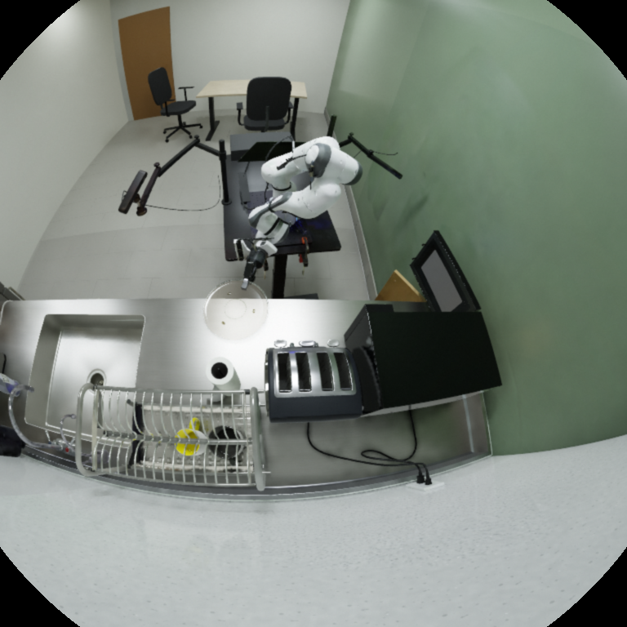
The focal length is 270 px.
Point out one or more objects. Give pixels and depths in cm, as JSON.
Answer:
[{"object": "glass turntable", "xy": [222, 315], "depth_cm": 99.7}, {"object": "black microwave", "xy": [392, 381], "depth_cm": 70.6}, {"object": "tap spout", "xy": [28, 388], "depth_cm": 54.1}, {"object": "white paper towel roll", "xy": [220, 376], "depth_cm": 84.0}, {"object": "dish drainer", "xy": [149, 438], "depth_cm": 55.1}]

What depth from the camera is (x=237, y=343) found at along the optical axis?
3.191 feet

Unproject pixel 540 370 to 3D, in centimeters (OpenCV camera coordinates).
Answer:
(73.9, 18.4, 64.3)

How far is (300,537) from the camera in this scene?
1.238ft

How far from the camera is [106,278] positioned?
1.900m

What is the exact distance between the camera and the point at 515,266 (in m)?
0.765

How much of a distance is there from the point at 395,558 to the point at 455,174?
4.577ft

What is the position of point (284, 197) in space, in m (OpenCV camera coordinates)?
(-0.104, -0.416, 0.905)

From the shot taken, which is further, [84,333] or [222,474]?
[84,333]

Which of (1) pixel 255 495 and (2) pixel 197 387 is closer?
(1) pixel 255 495

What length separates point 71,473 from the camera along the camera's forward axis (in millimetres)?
540

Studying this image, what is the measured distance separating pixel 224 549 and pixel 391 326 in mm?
705

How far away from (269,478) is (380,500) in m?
0.379

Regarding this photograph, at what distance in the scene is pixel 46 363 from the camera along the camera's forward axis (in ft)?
2.750

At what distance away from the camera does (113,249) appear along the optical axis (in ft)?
6.702

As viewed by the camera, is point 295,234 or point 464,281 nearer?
point 464,281

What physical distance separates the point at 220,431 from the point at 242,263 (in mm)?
1641

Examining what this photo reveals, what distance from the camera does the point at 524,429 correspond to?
672mm
